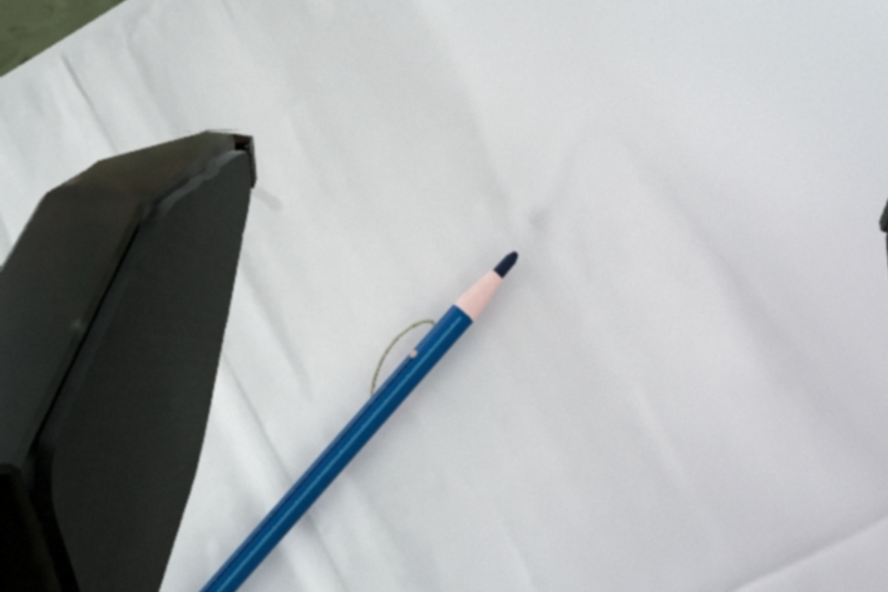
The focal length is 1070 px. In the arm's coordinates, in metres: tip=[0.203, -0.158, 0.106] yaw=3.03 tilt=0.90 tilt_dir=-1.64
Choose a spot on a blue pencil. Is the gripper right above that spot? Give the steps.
Blue pencil: pixel (301, 497)
Going straight down, the gripper lands at: (548, 390)
Offset right in the image ~ -0.060 m
Offset up in the image ~ -0.032 m
Image right, in the arm's axes = (cos(yaw), sin(yaw)) = (cos(3.03), sin(3.03)) = (-0.994, 0.111)
Image up, in the arm's axes = (-sin(yaw), cos(yaw)) = (-0.111, -0.994)
Move = offset right * image right + offset up * image up = -0.060 * (-0.994, 0.111) + (-0.032) * (-0.111, -0.994) = (0.063, 0.025) m
Target = tip + move = (0.203, -0.158) + (0.063, 0.025) = (0.266, -0.133) m
Length of the move = sqrt(0.063**2 + 0.025**2) = 0.068 m
Lined up (within 0.02 m)? 0.068 >= 0.02, so no
